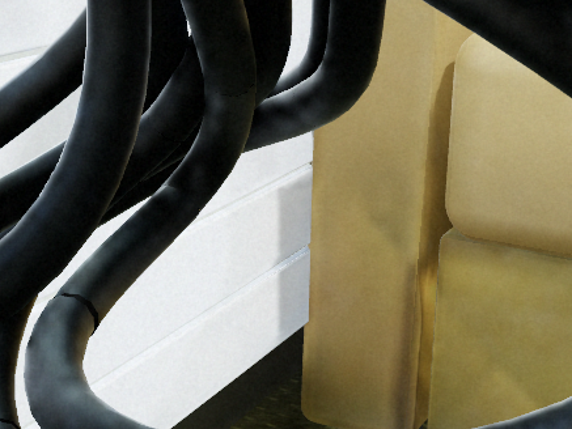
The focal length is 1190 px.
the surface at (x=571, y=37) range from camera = 0.11 m
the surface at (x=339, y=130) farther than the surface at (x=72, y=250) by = 0.84 m
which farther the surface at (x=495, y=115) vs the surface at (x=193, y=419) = the surface at (x=193, y=419)
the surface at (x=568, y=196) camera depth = 0.90 m
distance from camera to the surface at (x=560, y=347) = 0.95 m
